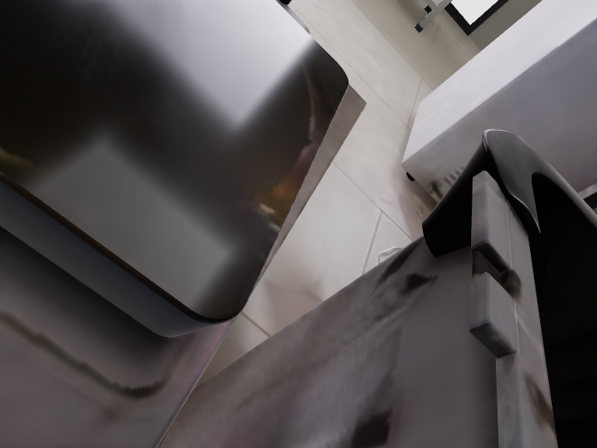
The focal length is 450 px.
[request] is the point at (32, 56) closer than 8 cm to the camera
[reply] no
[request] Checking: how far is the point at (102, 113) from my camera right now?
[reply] roughly 22 cm
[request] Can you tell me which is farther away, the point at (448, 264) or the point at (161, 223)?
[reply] the point at (448, 264)
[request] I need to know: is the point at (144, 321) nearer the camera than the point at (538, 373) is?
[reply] no
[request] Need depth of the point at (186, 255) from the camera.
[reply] roughly 21 cm
